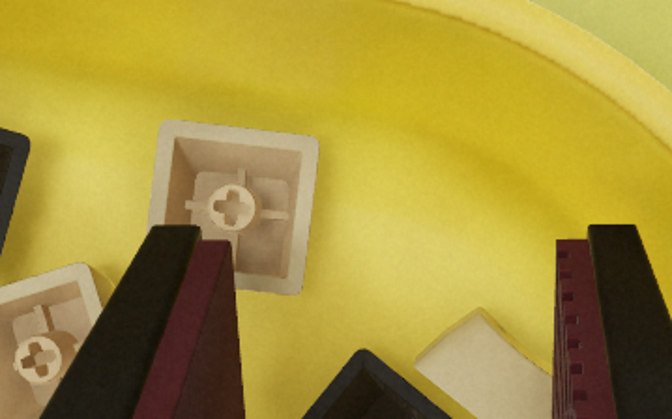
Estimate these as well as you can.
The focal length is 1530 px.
**Question:** Estimate the camera's range to point [62, 199]. Tell me briefly.
**Answer:** Measured from the camera, point [62, 199] is 7.2 inches away.

**Question:** How far into the scene is point [545, 378], counting from the camera? Tell me briefly.
**Answer:** In this image, the depth of point [545, 378] is roughly 6.4 inches.

**Question:** What is the range offset of point [452, 350] behind point [384, 21]? Tell me briefly.
**Answer:** Compared with point [384, 21], point [452, 350] is farther from the lens by 1.3 inches.

